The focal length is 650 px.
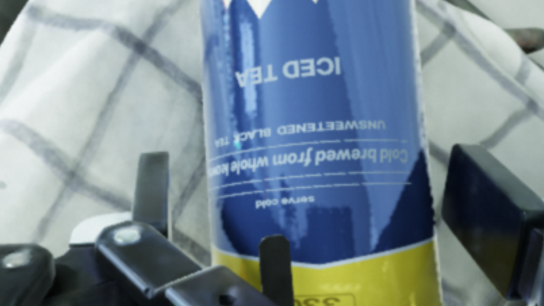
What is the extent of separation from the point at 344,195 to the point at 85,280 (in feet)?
0.20

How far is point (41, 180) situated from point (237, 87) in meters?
0.06

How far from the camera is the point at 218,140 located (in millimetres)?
158

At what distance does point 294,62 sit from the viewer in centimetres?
14.7

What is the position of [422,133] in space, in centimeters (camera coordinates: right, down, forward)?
(3.6, -0.5, 16.0)

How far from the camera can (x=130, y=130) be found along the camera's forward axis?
0.18 meters

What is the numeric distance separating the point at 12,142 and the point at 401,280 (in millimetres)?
99

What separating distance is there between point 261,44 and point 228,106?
1.7 centimetres

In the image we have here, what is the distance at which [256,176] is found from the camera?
148 millimetres

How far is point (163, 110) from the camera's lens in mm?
187

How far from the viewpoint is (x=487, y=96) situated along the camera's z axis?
227 mm

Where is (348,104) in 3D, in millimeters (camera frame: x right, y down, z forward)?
(17, -11, 146)

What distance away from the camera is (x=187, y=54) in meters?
0.19

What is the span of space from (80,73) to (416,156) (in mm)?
88

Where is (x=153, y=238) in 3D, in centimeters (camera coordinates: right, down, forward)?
(-2.1, 1.5, 11.3)

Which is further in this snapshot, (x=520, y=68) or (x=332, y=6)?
(x=520, y=68)

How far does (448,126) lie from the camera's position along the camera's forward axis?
22.1 cm

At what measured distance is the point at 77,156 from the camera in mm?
173

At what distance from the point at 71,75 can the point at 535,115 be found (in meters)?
0.16
